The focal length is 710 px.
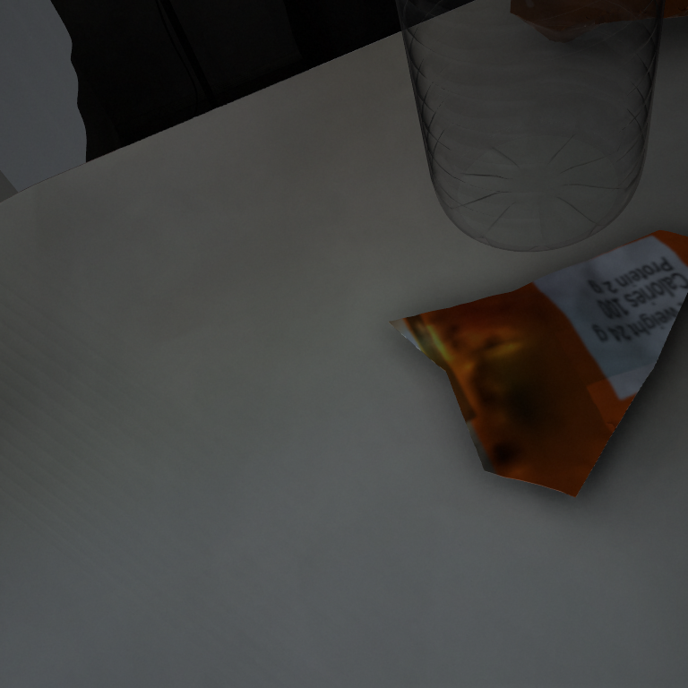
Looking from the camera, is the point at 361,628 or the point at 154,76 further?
the point at 154,76

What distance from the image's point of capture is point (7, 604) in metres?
0.190

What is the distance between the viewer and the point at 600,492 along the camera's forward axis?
0.555ft

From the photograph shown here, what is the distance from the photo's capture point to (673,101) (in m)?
0.238

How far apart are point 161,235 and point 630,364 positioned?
0.558 ft

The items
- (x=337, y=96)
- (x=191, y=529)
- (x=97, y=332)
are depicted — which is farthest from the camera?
(x=337, y=96)

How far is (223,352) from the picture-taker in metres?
0.223

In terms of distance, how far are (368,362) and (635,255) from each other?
0.080 m

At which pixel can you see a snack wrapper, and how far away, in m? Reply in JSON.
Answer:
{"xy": [567, 328], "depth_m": 0.180}

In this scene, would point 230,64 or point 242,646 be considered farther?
point 230,64

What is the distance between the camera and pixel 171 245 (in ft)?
0.847

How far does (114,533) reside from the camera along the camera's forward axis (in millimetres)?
195

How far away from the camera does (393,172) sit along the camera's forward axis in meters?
0.252

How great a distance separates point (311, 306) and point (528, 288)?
2.67 inches

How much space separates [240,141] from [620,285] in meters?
0.162

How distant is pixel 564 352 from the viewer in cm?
17.7

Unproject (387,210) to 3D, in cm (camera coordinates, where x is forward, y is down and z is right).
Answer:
(24.2, -4.6, 1.5)

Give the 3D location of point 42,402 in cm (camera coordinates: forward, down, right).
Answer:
(22.9, 1.9, -9.7)
